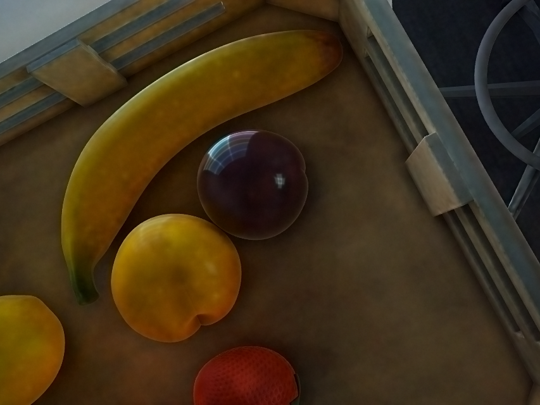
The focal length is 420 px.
- Could you work out the distance between the spot at pixel [409, 298] and the peach at [181, 283], in cm?
- approx. 11.2 centimeters
- From where this photo was taken, how far away is the yellow banana at [283, 54], in cm?
- approx. 20.0 centimeters
- Is the dark purple plum at [259, 168] less than 40 centimeters from the camera?
- yes
